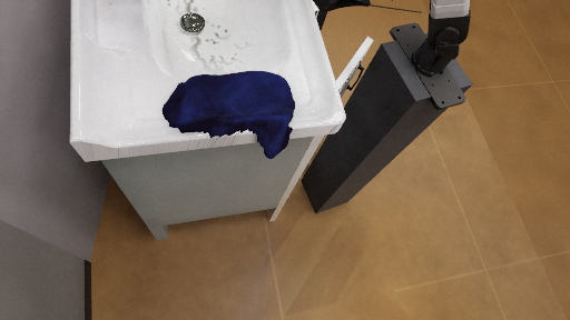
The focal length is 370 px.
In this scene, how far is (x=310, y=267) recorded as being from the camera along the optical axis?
1302 millimetres

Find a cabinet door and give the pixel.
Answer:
(344, 78)

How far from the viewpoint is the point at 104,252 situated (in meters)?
1.21

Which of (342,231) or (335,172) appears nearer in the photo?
(335,172)

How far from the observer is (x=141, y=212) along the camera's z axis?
37.30 inches

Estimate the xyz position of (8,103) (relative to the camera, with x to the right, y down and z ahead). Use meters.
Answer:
(-0.512, -0.104, 0.684)

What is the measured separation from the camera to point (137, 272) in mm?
1200

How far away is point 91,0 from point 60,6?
0.23 metres

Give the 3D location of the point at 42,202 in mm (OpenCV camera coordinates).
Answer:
(-555, 98, 847)

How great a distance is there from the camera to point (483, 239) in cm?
146.2

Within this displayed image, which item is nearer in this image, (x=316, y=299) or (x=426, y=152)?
(x=316, y=299)

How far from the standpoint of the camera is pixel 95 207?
118.9 cm

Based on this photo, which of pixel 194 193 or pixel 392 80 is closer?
pixel 392 80

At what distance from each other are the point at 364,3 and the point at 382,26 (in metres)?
0.94

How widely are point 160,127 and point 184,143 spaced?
0.05 metres

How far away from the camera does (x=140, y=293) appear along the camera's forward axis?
1.18m

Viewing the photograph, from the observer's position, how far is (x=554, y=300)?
141.0cm

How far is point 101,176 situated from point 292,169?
712 mm

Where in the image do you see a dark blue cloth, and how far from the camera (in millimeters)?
(224,110), 633 millimeters
